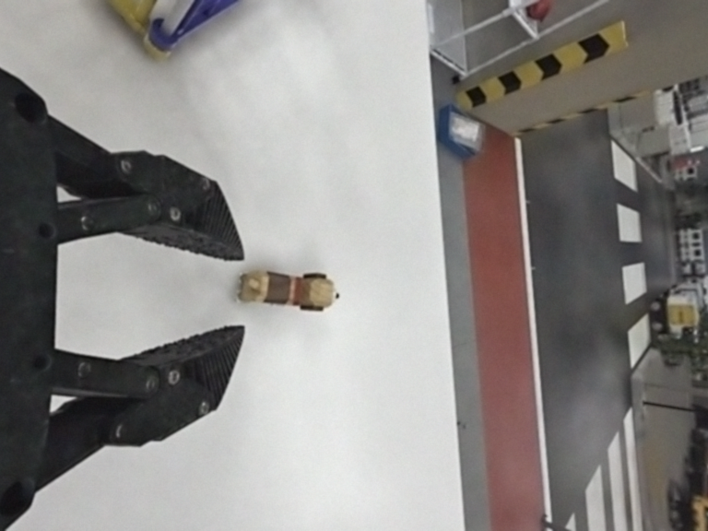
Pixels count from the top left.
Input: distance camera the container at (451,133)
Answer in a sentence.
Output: The range from the camera to the container at (451,133) is 196.6 cm.
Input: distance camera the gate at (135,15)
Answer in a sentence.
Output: The range from the camera to the gate at (135,15) is 20.8 cm.
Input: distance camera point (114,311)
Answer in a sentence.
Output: The range from the camera to point (114,311) is 20.3 cm.
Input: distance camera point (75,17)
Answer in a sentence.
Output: The range from the camera to point (75,17) is 20.0 cm.
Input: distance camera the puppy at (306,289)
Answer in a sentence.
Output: The range from the camera to the puppy at (306,289) is 24.4 cm.
